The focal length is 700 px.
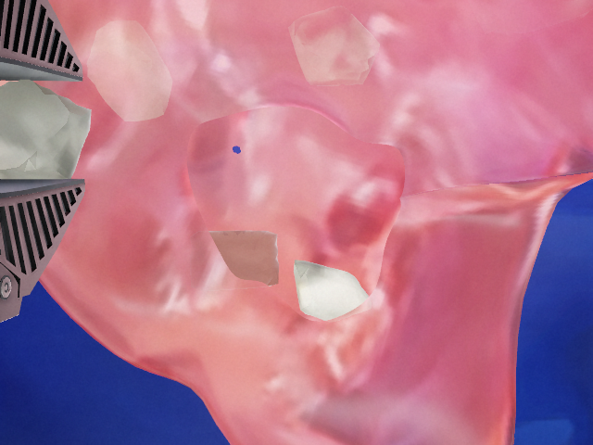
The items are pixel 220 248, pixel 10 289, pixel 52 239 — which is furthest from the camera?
pixel 220 248

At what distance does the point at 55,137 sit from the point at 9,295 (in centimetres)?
5.0

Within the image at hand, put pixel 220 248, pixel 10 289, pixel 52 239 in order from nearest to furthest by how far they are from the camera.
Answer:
1. pixel 10 289
2. pixel 52 239
3. pixel 220 248

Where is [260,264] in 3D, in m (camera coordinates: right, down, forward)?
(-0.013, 0.016, 0.263)

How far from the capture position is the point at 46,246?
0.594 ft

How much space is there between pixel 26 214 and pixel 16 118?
3.7 centimetres

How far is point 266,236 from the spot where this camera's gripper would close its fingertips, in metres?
0.097

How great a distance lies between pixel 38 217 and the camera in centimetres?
17.3

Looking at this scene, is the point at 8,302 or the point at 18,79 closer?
the point at 8,302

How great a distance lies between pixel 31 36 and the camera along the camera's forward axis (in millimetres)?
167

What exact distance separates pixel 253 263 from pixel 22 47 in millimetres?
122

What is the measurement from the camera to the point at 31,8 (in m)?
0.169

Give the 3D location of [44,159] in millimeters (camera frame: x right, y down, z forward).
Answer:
(-69, -17, 191)

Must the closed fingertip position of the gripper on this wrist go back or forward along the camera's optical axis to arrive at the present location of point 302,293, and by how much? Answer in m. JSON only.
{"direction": "forward", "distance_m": 0.071}

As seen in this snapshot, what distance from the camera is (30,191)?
0.169 m

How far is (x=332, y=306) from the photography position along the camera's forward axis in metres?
0.270

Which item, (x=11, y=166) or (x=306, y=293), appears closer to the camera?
(x=11, y=166)

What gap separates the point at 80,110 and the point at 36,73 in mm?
19

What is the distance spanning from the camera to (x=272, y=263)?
26.8 centimetres

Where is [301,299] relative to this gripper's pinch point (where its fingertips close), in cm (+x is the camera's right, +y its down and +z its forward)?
(7.7, 5.7, 7.2)

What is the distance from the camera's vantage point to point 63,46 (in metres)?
0.188

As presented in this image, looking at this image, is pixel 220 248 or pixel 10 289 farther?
pixel 220 248

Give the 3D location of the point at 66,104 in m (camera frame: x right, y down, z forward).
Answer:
(-0.064, -0.033, 0.195)

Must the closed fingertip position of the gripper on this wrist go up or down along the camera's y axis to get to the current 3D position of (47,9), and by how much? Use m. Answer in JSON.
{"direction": "up", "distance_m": 0.027}

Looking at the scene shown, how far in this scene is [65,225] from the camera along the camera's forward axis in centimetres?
18.9
